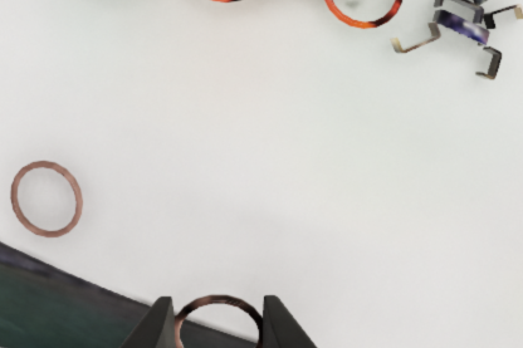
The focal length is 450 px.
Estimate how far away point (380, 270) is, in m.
0.138
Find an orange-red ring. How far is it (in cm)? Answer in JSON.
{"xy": [356, 23], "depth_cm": 11.6}
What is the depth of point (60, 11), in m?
0.116
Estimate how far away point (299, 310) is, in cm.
14.0
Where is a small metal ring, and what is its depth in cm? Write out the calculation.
Location: (229, 299)
Edge pixels: (174, 334), (262, 334)
Apparent size = 262 - 174 = 88 px
Physical size ≈ 2.2 cm
Depth = focal length · physical size / apparent size = 450 · 2.2 / 88 = 11.3 cm
